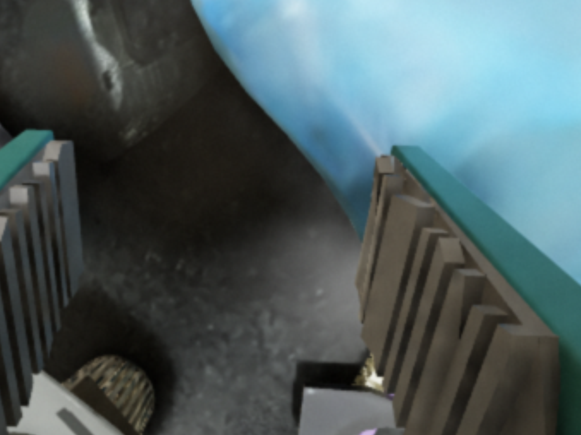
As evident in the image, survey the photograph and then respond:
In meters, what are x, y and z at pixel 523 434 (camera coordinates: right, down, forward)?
(0.017, 0.017, 0.043)

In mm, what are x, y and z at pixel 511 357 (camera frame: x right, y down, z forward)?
(16, 11, 42)

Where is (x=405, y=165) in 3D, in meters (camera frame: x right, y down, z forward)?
(0.015, -0.007, 0.075)

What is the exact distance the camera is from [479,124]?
152mm

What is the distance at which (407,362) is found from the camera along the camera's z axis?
0.06 m

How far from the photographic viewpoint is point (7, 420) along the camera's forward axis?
0.05 meters

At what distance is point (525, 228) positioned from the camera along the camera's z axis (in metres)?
0.15

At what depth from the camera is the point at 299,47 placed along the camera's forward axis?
133mm

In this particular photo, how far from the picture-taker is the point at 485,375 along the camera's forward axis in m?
0.04

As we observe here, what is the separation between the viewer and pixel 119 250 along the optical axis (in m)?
0.26

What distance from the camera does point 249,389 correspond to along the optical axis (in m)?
0.27

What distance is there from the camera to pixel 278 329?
267 mm
